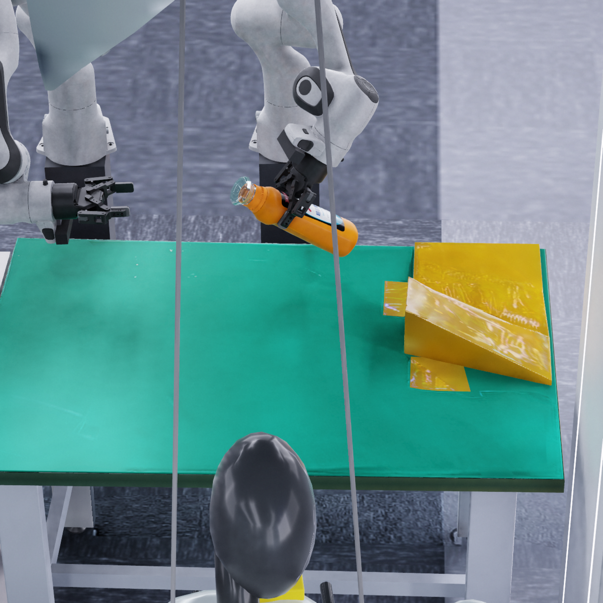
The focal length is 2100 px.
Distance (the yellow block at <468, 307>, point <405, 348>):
0.16 m.
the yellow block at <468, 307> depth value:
4.34 m.
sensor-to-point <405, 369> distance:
4.29 m.
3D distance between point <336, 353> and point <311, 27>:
0.68 m.
